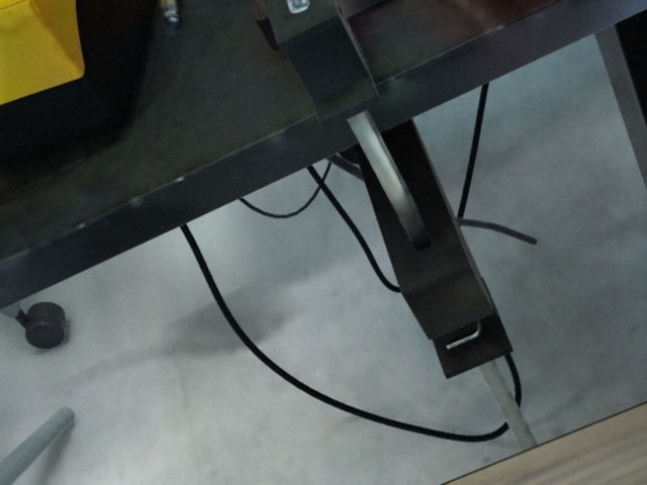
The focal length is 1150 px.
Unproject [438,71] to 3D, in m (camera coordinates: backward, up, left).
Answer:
(-0.327, 0.049, -0.033)

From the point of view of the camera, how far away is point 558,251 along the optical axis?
118.9 cm

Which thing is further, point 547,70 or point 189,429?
point 547,70

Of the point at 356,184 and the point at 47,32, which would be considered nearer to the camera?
the point at 47,32

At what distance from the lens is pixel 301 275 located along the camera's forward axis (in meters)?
1.333

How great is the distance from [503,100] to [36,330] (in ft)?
2.062

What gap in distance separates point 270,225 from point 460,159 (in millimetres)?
248

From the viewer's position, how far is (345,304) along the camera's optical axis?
4.182ft

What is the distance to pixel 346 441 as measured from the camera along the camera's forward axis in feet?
3.788

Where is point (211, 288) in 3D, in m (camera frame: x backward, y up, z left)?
(-0.906, -0.036, 0.088)

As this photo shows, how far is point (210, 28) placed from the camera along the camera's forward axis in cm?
38.4

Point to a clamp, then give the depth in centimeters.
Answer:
(399, 182), 32.9 centimeters

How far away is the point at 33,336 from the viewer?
140.8 centimetres

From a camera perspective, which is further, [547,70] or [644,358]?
[547,70]

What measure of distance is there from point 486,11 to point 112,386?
3.546 feet

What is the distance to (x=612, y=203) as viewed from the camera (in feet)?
3.927

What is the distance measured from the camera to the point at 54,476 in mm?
1288

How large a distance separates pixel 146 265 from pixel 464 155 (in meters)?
0.427
